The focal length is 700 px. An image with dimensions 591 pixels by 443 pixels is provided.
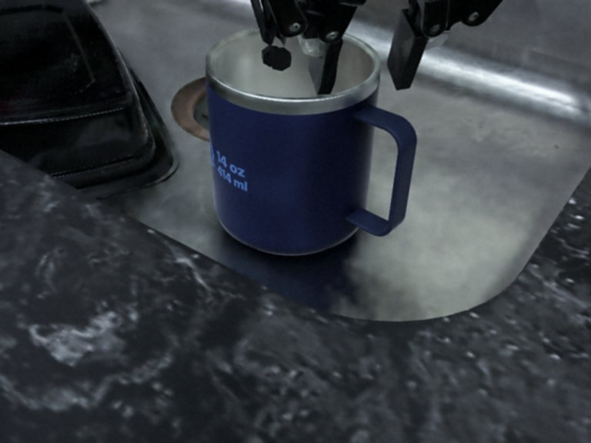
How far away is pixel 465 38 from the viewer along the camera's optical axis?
53.7cm

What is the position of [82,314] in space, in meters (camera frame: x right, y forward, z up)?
(-0.048, 0.158, -0.021)

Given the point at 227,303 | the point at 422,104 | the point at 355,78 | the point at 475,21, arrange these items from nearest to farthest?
the point at 227,303
the point at 475,21
the point at 355,78
the point at 422,104

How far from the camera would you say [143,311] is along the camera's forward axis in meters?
0.159

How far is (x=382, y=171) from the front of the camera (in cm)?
45.9

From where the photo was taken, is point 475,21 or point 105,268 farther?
point 475,21

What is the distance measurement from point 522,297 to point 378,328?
3.7 centimetres

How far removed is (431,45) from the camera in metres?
0.354

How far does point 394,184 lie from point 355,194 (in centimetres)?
3.7

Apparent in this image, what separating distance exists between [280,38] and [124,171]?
0.158 metres

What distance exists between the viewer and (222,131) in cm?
35.3

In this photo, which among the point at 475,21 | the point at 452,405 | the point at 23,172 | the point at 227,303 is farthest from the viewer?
the point at 475,21

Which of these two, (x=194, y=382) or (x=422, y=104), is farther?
(x=422, y=104)

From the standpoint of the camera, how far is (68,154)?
0.418 metres

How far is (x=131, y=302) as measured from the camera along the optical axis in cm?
16.1

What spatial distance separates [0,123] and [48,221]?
24.2cm

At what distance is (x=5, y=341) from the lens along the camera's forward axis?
15.1 centimetres

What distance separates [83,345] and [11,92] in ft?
1.043

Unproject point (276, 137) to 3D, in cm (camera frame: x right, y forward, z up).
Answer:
(-0.9, 33.6, 4.0)

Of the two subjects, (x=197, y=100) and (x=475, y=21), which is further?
(x=197, y=100)

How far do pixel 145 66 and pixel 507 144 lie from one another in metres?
0.287

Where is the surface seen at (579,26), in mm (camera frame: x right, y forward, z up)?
(195, 486, 134)

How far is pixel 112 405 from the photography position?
13.9 centimetres
